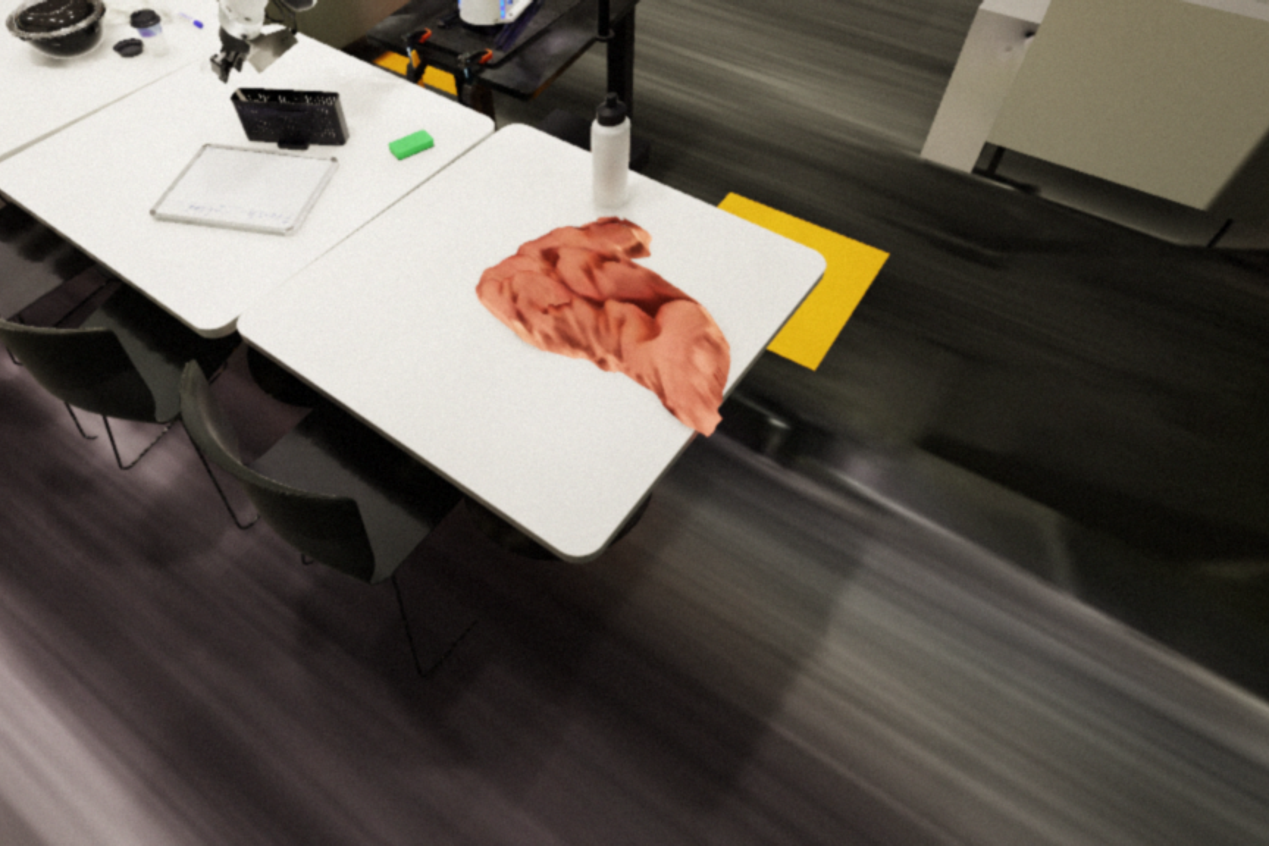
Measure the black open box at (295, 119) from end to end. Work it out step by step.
Physical span: about 26.3 cm
Edge pixels: (238, 117), (346, 122)
Apparent span = sqrt((346 - 238)^2 + (122 - 117)^2) = 108 px
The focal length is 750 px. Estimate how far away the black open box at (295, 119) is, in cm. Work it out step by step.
Depth = focal length * physical span / apparent span = 750 * 26.3 / 108 = 182.6 cm
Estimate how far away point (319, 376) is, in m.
1.45
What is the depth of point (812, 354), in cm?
243.3
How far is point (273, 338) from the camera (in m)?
1.51
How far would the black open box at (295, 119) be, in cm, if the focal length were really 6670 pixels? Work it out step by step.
Depth = focal length * physical span / apparent span = 6670 * 26.3 / 108 = 1624.3 cm
